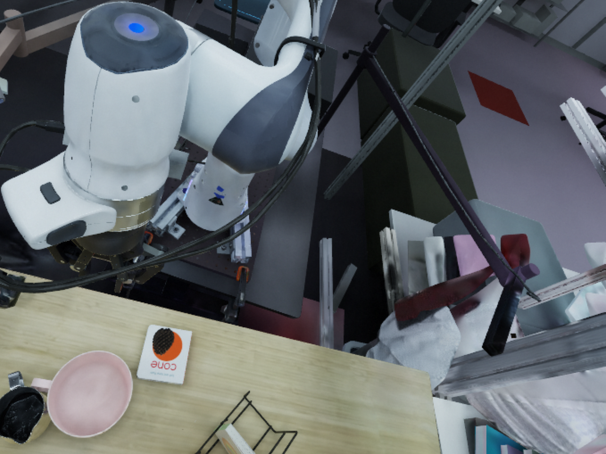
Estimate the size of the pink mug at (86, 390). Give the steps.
Physical span ~ 14.0 cm
Edges: (70, 359), (107, 429)
Span in pixels = sqrt((107 - 70)**2 + (429 - 359)**2) = 79 px
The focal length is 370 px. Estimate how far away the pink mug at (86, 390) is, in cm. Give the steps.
Distance = focal length * physical span / span in pixels = 370 * 14.0 / 79 = 65.6 cm
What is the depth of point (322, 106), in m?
1.37
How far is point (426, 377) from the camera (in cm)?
91.9
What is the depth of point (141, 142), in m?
0.27
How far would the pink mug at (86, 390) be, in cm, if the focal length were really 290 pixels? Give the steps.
Distance = focal length * physical span / span in pixels = 290 * 14.0 / 79 = 51.4 cm
